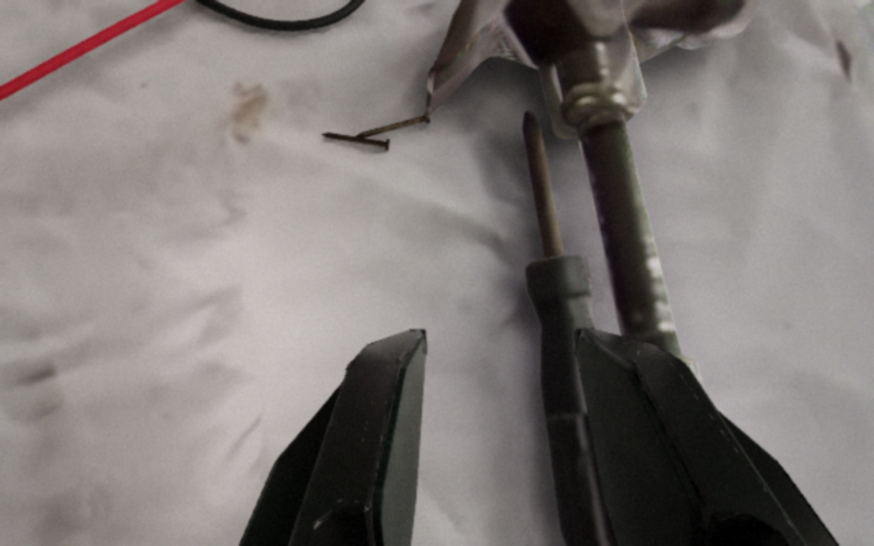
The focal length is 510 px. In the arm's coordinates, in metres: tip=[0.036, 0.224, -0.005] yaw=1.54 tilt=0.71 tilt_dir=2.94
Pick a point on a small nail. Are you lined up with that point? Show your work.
Small nail: pixel (395, 126)
Going straight down, the gripper lands at: (461, 359)
Error right in the image ≈ -0.022 m
Error up in the image ≈ 0.076 m
Image right, in the arm's axes = (cos(yaw), sin(yaw)) = (cos(1.54), sin(1.54)) = (0.031, 1.000)
Image up, in the arm's axes = (-sin(yaw), cos(yaw)) = (-1.000, 0.031)
Move = error right × image right + error up × image up = -0.022 × (0.031, 1.000) + 0.076 × (-1.000, 0.031) = (-0.077, -0.020) m
Target = tip + move = (0.036, 0.224) + (-0.077, -0.020) = (-0.041, 0.204) m
Length of the move = √((-0.077)² + (-0.020)²) = 0.080 m
Lined up (within 0.02 m)? 0.080 ≥ 0.02, so no
